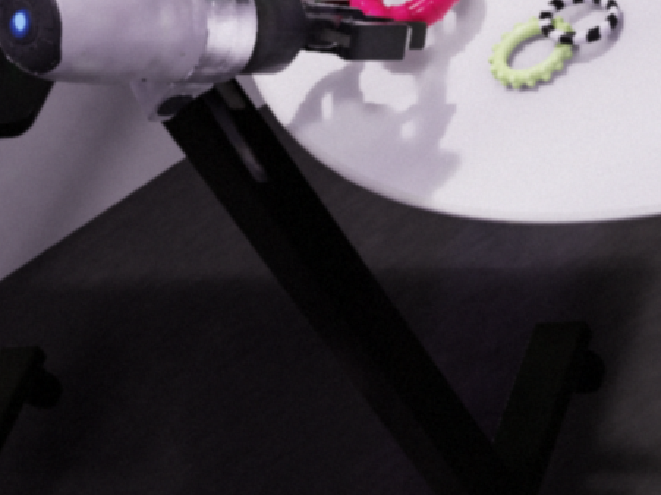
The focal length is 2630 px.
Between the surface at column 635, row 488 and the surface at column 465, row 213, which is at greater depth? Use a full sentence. Between the surface at column 635, row 488 and the surface at column 465, row 213, the one lying at greater depth is the surface at column 635, row 488.
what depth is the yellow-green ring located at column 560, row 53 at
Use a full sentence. Relative to the camera, the yellow-green ring located at column 560, row 53 sits at a depth of 1.91 m.
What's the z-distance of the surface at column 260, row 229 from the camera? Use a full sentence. Relative to the camera, the surface at column 260, row 229 sits at a depth of 2.67 m.
